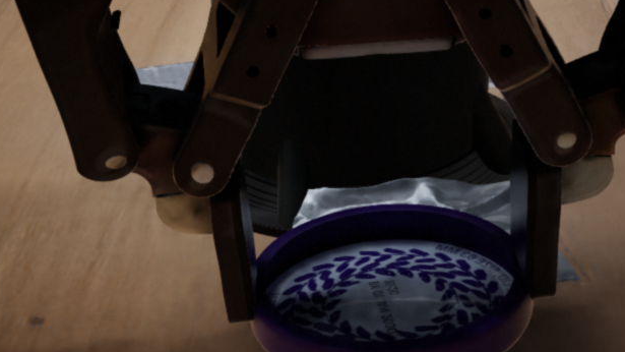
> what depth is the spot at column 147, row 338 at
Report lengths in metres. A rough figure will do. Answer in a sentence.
Along the camera's viewing axis, the spot at column 147, row 338 is 0.35 m out.
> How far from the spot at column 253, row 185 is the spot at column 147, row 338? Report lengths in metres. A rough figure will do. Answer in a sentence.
The distance separating the spot at column 147, row 338 and the spot at column 253, row 185 is roughly 0.07 m.
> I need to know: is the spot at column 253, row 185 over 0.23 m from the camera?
Yes
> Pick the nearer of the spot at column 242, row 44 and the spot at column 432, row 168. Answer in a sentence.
Of the spot at column 242, row 44 and the spot at column 432, row 168, nearest the camera position is the spot at column 242, row 44.
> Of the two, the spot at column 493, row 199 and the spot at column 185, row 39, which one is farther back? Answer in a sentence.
Depth comparison of the spot at column 493, row 199 and the spot at column 185, row 39: the farther is the spot at column 185, row 39.
